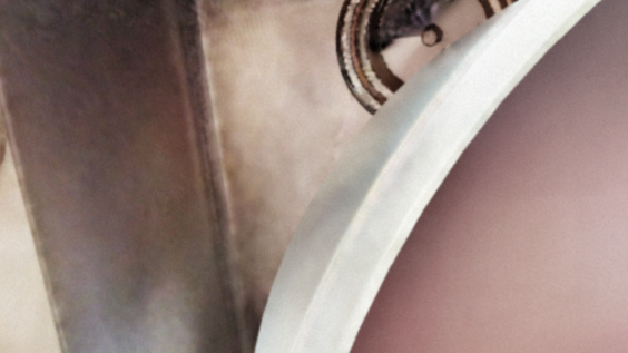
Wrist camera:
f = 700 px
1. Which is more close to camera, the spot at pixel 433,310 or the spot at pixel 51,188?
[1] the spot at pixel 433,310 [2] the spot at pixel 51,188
[1] the spot at pixel 433,310
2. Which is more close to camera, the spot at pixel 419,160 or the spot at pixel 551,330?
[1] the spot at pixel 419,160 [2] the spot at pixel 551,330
[1] the spot at pixel 419,160
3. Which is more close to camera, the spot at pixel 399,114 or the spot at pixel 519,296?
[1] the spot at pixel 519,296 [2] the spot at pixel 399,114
[2] the spot at pixel 399,114
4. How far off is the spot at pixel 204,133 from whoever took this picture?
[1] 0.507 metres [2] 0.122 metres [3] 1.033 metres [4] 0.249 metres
[1] 0.507 metres
